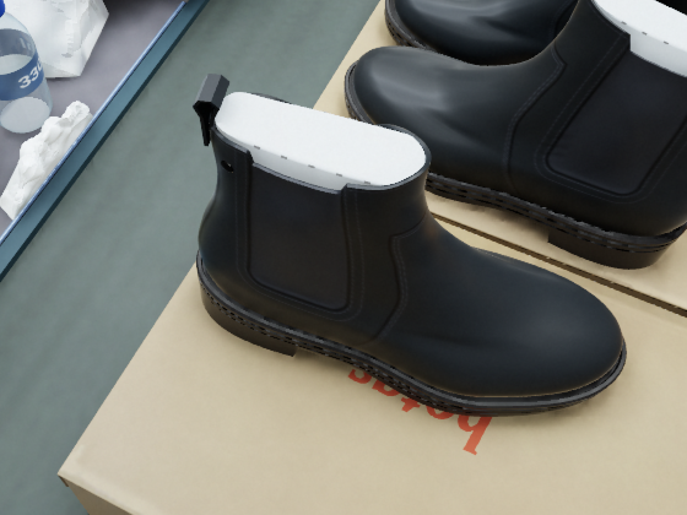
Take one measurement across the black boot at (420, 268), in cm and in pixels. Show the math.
Real span ~ 24.4 cm
Opposite edges: (212, 194), (625, 341)
Span in pixels = sqrt((625 - 212)**2 + (341 - 194)**2) = 438 px
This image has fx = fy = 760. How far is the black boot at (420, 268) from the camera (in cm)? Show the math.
Distance from the camera = focal length * real span / span in pixels = 760 * 24.4 / 438 = 42.3 cm
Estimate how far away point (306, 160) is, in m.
0.357
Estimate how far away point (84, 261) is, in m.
0.640
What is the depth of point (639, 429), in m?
0.442
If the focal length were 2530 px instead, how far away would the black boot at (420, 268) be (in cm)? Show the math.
Distance from the camera = focal length * real span / span in pixels = 2530 * 24.4 / 438 = 140.9 cm
